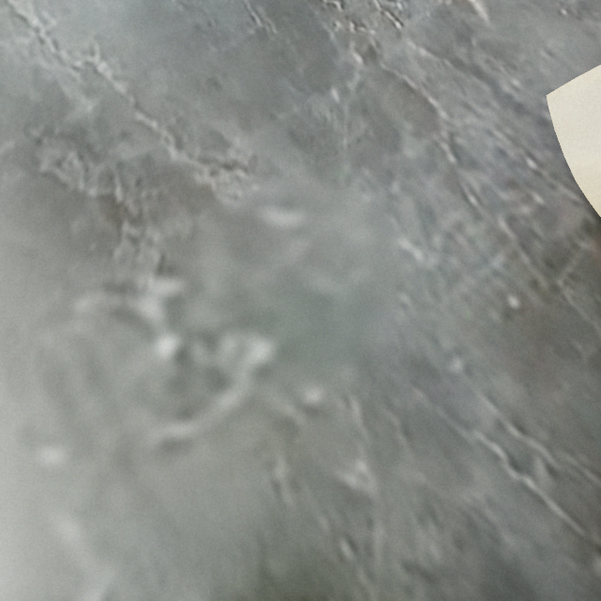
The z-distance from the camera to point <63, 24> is 17.0 cm.
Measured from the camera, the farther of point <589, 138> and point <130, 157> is point <130, 157>.
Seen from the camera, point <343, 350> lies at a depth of 13.7 cm.
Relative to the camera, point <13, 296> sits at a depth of 14.1 cm.
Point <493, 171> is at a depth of 15.5 cm.
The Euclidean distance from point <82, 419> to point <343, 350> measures 5.5 cm.
